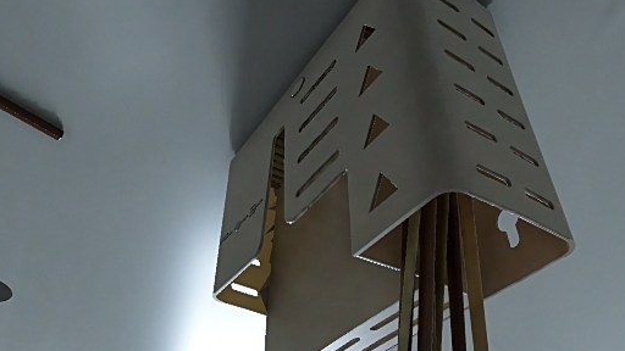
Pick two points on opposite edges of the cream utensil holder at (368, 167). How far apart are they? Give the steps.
Physical size ≈ 20.3 cm
Edge pixels: (218, 248), (517, 87)
Apparent size = √((517 - 218)² + (248 - 87)²) = 340 px
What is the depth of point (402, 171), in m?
0.218
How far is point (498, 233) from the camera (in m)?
0.265
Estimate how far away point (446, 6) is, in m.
0.283
